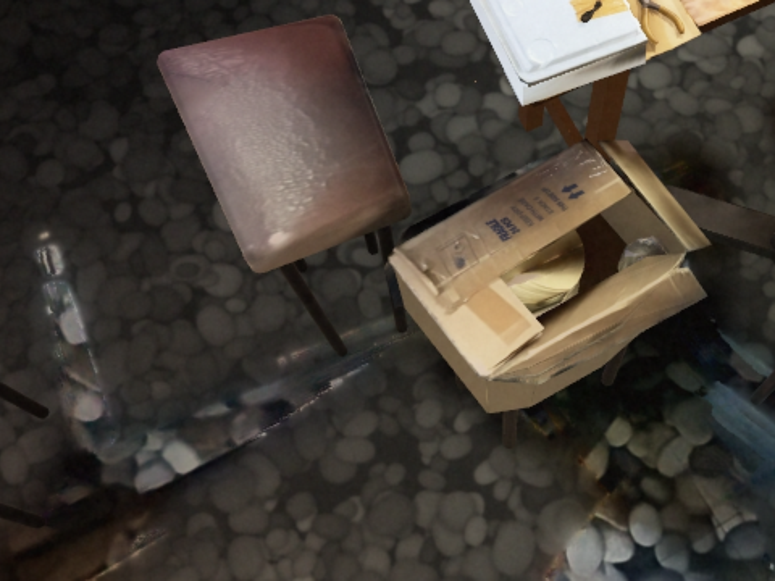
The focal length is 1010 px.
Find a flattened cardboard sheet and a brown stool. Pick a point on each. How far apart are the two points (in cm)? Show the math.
Flattened cardboard sheet: pixel (677, 39), depth: about 154.3 cm
Brown stool: pixel (254, 128), depth: about 154.8 cm
Difference across the image: about 66.3 cm
Depth difference = 154.8 - 154.3 = 0.5 cm
Total distance = sqrt(difference across the image^2 + depth difference^2) = sqrt(66.3^2 + 0.5^2) = 66.3 cm
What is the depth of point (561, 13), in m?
1.470
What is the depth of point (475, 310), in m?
1.518
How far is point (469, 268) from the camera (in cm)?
154.4
